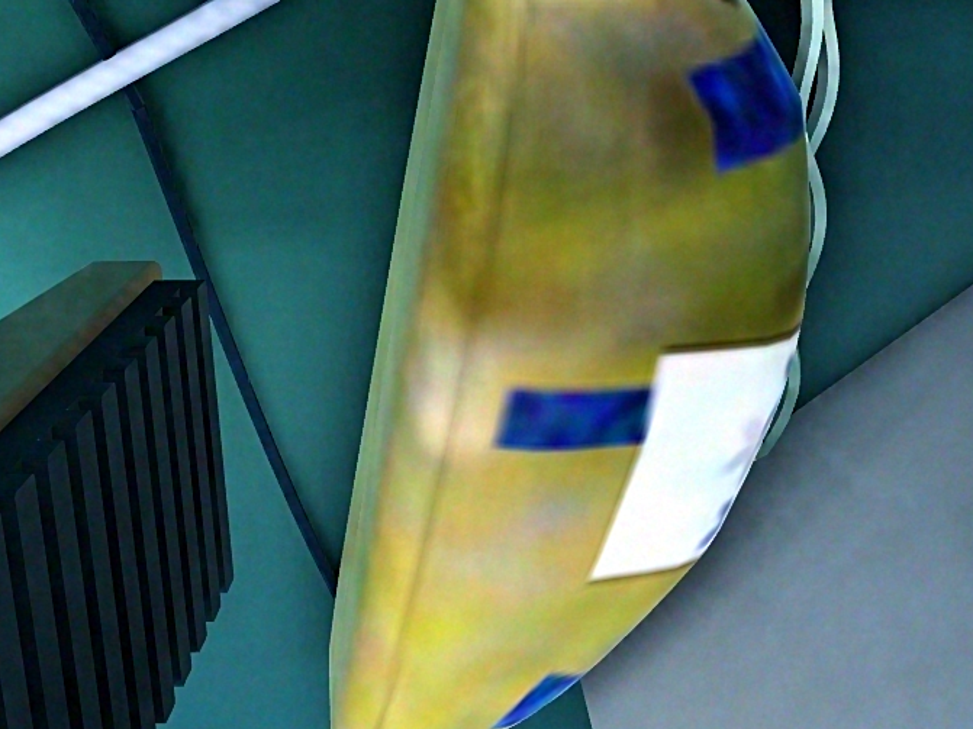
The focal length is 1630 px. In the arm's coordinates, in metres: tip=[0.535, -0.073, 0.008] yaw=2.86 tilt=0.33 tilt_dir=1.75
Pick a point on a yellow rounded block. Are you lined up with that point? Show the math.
Yellow rounded block: pixel (522, 318)
Spot straight below the gripper: (533, 194)
Error right in the picture ≈ -0.001 m
Error up in the picture ≈ -0.010 m
Picture right, in the arm's axes = (cos(yaw), sin(yaw)) = (cos(2.86), sin(2.86)) = (-0.961, 0.278)
Picture up, in the arm's axes = (-sin(yaw), cos(yaw)) = (-0.278, -0.961)
Move = error right * picture right + error up * picture up = -0.001 * (-0.961, 0.278) + (-0.010) * (-0.278, -0.961) = (0.004, 0.009) m
New position = tip + move = (0.535, -0.073) + (0.004, 0.009) = (0.539, -0.064) m
Distance to move = sqrt(0.004^2 + 0.009^2) = 0.010 m
Lined up (within 0.02 m)? 0.010 < 0.02, so yes
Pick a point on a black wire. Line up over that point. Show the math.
Black wire: pixel (263, 431)
Spot straight below the gripper: (533, 194)
Error right in the picture ≈ -0.025 m
Error up in the picture ≈ -0.037 m
Picture right, in the arm's axes = (cos(yaw), sin(yaw)) = (cos(2.86), sin(2.86)) = (-0.961, 0.278)
Picture up, in the arm's axes = (-sin(yaw), cos(yaw)) = (-0.278, -0.961)
Move = error right * picture right + error up * picture up = -0.025 * (-0.961, 0.278) + (-0.037) * (-0.278, -0.961) = (0.034, 0.029) m
New position = tip + move = (0.535, -0.073) + (0.034, 0.029) = (0.569, -0.044) m
Distance to move = sqrt(0.034^2 + 0.029^2) = 0.045 m
Lined up before the move (within 0.02 m)? 0.045 >= 0.02, so no
